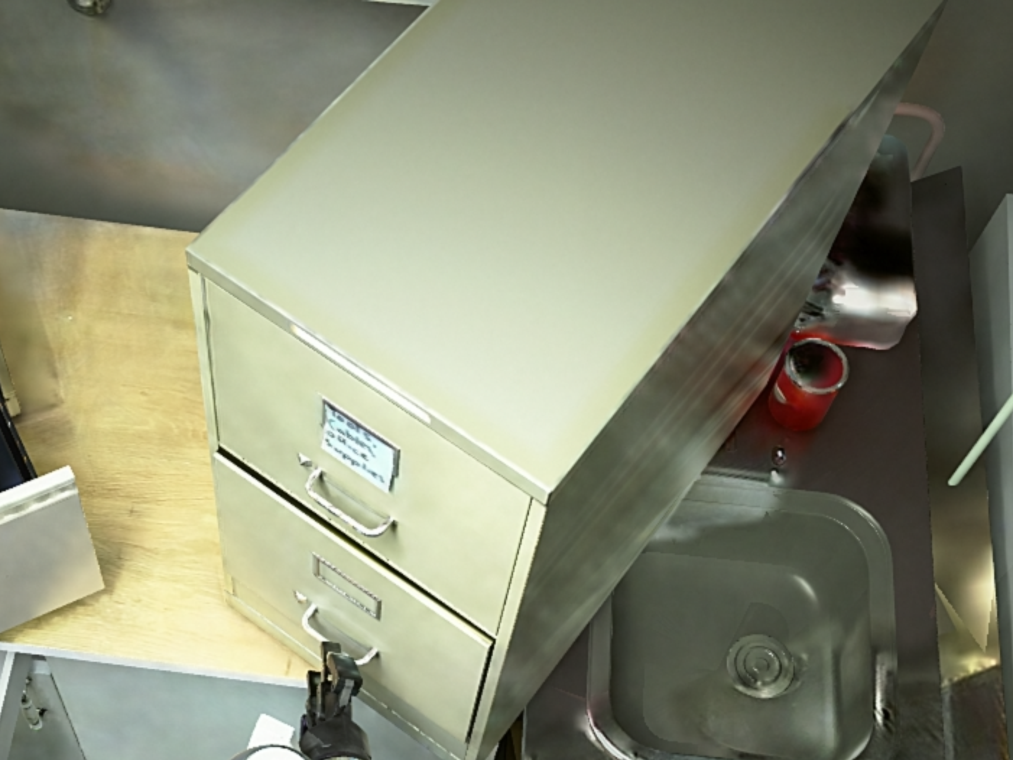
the red cylindrical container at column 812, row 382 est. width (m):
0.08
the red cylindrical container at column 812, row 382 tip-to-tip length (m):
0.13
camera-nearest of the red cylindrical container at column 812, row 382 and the paper note:
paper note
